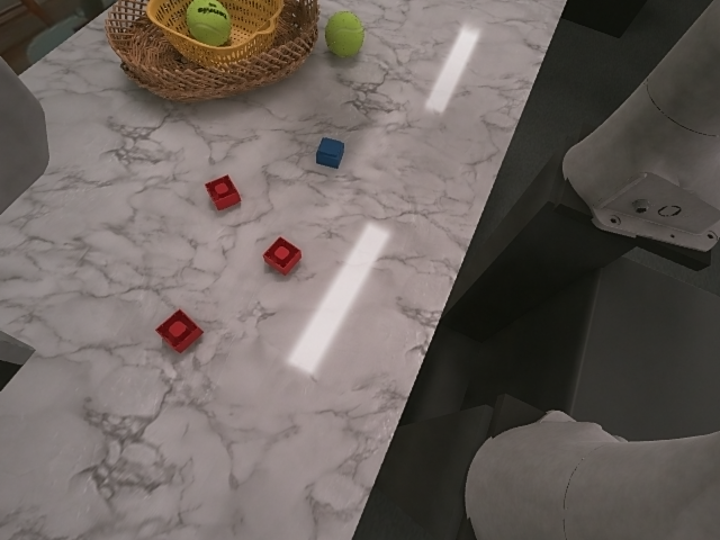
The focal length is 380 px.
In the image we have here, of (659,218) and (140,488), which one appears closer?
(140,488)

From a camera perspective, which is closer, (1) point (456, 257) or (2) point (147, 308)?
(2) point (147, 308)

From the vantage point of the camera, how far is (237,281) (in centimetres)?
45.1

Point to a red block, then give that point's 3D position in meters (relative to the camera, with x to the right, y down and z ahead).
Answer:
(180, 336), at (-0.189, 0.071, 0.401)

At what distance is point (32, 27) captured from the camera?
2.507 feet

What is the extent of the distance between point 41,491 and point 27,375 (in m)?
0.114

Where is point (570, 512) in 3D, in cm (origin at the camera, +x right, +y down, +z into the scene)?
(13.1, 15.0, 23.5)

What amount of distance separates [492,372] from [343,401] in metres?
0.568

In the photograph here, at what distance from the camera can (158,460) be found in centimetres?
36.8

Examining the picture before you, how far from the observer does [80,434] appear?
37.2cm

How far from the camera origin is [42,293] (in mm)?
428

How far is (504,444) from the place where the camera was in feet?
1.188

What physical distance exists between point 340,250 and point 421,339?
0.484ft

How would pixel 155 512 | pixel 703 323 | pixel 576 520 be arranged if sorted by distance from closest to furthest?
pixel 576 520, pixel 155 512, pixel 703 323

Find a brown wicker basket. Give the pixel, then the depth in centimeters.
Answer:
(151, 64), 56.9 centimeters

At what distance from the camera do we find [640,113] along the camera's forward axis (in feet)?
1.412

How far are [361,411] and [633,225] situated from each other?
0.431 m

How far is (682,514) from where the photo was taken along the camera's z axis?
16.6 centimetres

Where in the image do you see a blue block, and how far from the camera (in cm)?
(332, 155), 51.5 cm

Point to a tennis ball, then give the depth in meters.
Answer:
(351, 37), 0.587 meters

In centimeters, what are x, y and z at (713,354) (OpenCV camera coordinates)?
(51.8, 12.4, 55.7)
